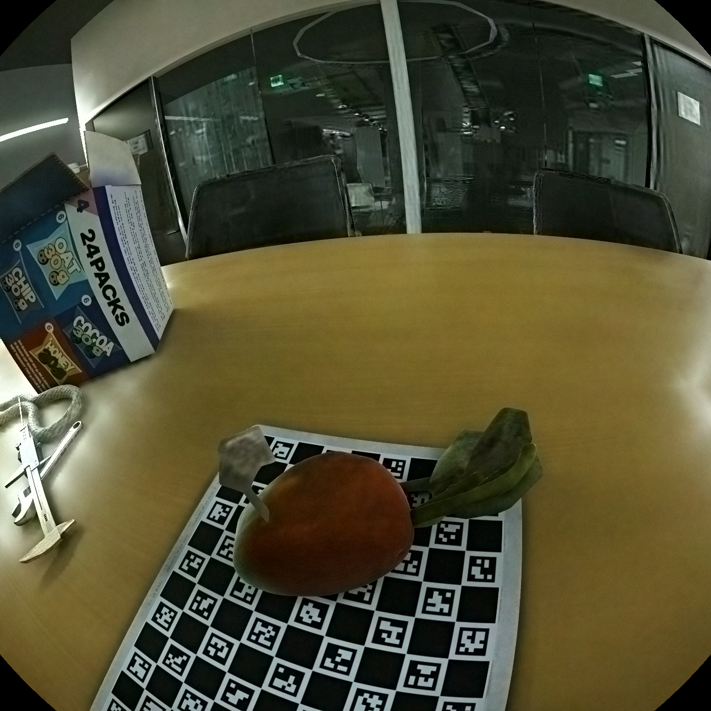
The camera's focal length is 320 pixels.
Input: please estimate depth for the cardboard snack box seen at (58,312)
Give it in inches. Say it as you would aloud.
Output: Eleven inches.
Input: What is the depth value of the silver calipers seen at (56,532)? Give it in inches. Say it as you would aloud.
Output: Six inches.
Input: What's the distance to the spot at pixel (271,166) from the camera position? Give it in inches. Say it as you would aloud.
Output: Twenty-nine inches.
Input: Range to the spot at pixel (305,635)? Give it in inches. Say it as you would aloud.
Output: Four inches.
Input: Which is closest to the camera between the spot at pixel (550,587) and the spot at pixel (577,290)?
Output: The spot at pixel (550,587).
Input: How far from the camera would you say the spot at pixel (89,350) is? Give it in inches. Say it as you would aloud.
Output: Thirteen inches.
